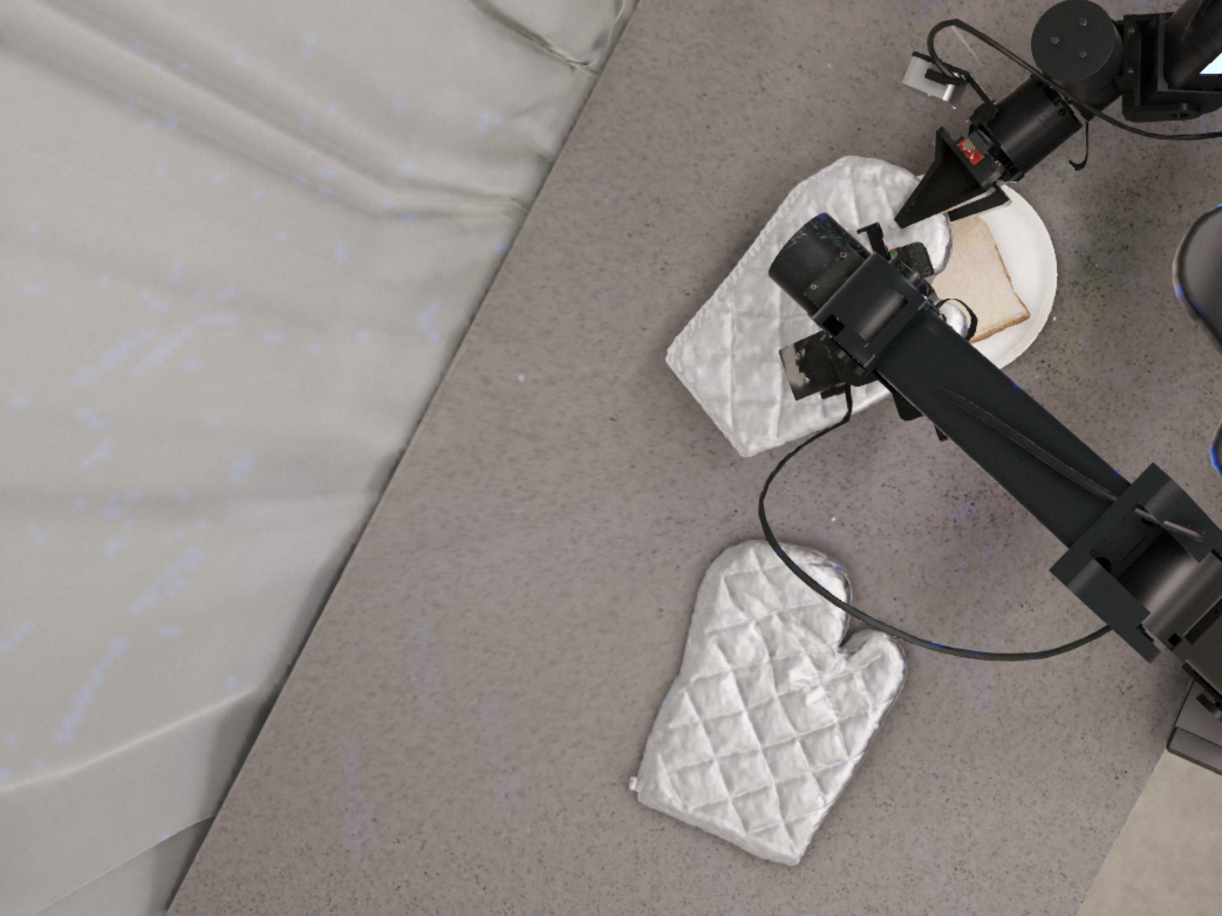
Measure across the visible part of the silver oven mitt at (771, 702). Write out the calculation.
True size ≈ 18.4 cm
Edges: (682, 662), (869, 747)
Size in the image = √((869 − 682)² + (747 − 662)²) = 205 px
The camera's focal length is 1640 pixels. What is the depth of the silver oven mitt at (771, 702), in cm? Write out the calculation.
Distance from the camera = focal length × true size / size in the image = 1640 × 18.4 / 205 = 147.2 cm
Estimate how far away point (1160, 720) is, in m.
1.433
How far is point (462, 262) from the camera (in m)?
1.466
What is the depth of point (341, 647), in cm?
154.4
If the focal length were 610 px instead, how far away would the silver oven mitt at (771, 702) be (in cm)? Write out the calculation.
Distance from the camera = focal length × true size / size in the image = 610 × 18.4 / 205 = 54.8 cm
